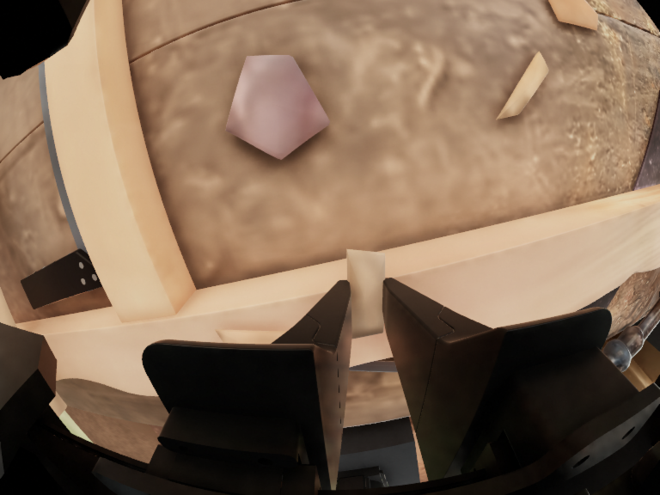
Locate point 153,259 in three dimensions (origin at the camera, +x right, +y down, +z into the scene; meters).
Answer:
(-0.088, 0.006, 0.127)

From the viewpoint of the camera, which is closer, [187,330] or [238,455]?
[238,455]

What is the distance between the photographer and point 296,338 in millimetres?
63

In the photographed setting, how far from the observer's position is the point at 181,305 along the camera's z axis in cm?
14.2

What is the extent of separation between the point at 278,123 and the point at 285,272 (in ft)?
0.252

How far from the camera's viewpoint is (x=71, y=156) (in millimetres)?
104

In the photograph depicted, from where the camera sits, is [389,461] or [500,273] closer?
[500,273]

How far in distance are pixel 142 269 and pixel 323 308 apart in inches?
4.09

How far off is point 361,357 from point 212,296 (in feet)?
0.277

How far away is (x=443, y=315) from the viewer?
2.71 inches

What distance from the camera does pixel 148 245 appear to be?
0.124 m

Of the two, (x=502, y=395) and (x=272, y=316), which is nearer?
(x=502, y=395)

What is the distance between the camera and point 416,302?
0.263 feet

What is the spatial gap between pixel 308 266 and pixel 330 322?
0.086 metres

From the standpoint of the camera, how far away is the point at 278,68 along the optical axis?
4.58 inches

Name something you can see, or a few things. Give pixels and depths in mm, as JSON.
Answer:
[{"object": "pale splinter", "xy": [532, 79], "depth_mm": 114}, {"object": "flat purple scrap", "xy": [262, 117], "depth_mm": 124}]

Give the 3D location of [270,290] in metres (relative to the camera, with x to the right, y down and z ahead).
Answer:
(-0.029, 0.021, 0.139)

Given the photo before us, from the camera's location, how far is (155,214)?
0.134 metres
